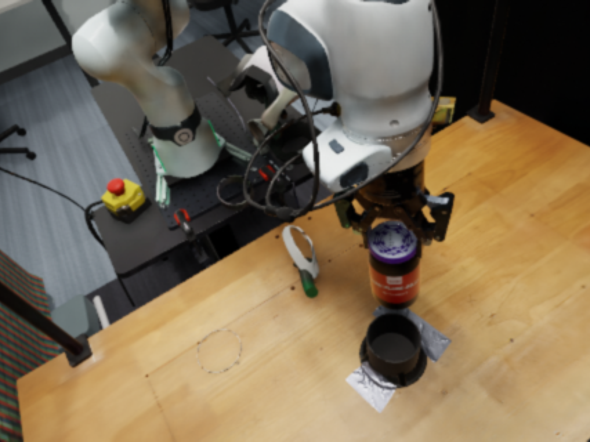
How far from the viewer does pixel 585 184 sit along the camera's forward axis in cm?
86.5

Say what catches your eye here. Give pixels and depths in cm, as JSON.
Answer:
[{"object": "black bottle holder", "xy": [401, 350], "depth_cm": 70.7}, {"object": "jar", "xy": [400, 281], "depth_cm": 59.4}, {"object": "stop button", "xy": [123, 206], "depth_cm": 100.8}, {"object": "wide ring", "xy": [239, 205], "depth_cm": 98.4}]

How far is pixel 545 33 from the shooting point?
934 mm

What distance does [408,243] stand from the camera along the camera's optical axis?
0.57 meters

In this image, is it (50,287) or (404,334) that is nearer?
(404,334)

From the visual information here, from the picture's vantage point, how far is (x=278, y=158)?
1.10 metres

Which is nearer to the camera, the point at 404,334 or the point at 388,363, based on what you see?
the point at 388,363

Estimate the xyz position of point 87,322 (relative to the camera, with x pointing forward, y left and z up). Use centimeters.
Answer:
(174.8, 83.8, -41.0)

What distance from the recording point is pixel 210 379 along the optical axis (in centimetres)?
73.3

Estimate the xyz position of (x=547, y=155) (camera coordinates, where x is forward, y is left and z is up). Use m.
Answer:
(0.931, -0.528, 0.137)

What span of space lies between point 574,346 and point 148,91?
87.2 centimetres

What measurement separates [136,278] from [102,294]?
0.16 metres

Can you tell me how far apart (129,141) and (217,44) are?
557 millimetres

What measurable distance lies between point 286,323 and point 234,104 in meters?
0.76

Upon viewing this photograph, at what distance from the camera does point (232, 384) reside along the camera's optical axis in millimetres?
721

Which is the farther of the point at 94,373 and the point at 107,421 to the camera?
the point at 94,373

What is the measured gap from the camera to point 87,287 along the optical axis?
6.696 feet

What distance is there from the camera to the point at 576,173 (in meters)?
0.89
